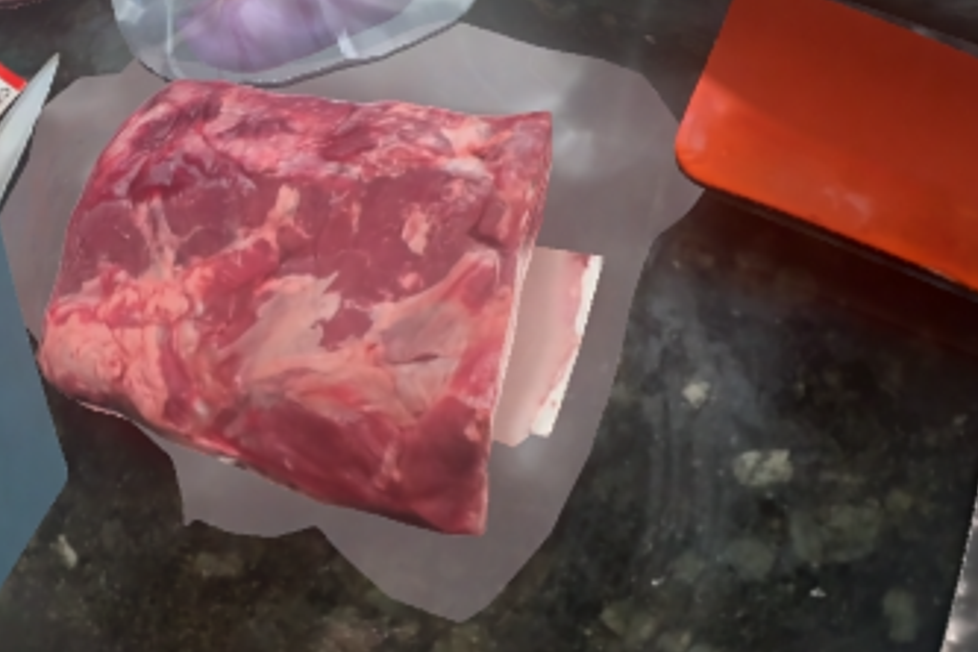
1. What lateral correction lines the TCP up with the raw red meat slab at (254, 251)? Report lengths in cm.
left by 12.9
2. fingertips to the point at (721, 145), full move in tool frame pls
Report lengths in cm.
right by 10.4, down by 11.4 and forward by 42.2
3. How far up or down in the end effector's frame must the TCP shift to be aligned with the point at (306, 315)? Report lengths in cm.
down by 17.3
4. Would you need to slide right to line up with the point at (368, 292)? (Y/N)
N
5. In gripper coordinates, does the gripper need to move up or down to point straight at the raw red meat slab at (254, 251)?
down
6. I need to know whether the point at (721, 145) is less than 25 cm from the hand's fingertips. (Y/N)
N
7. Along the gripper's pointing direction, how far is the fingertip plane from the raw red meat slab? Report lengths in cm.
35.5
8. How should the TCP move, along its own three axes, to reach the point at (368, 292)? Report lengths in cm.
left by 7.1, down by 16.1 and forward by 33.9
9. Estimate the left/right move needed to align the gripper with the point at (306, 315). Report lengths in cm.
left by 10.1
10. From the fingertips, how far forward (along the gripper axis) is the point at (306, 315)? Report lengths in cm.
33.6
